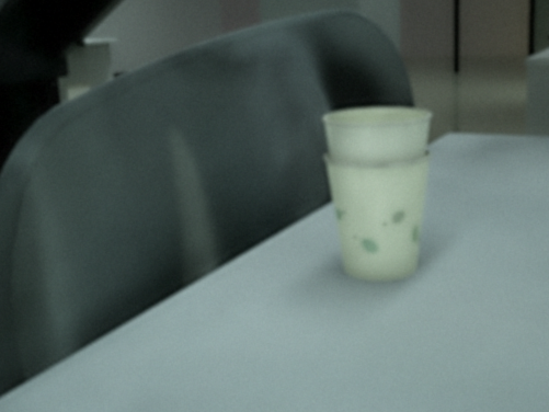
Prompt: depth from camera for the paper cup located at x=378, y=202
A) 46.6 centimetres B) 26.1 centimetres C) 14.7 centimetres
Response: A) 46.6 centimetres

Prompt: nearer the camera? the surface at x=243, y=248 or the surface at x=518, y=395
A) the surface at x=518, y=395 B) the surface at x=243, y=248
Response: A) the surface at x=518, y=395

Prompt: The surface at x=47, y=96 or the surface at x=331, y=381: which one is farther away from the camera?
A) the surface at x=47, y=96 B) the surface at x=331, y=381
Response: A) the surface at x=47, y=96

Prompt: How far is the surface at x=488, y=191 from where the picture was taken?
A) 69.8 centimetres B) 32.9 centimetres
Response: A) 69.8 centimetres

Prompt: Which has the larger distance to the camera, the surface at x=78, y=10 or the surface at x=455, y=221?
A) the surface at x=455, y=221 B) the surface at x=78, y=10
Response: B) the surface at x=78, y=10

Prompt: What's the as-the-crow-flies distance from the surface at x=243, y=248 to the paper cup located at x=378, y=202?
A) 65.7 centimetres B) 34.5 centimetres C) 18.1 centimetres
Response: C) 18.1 centimetres

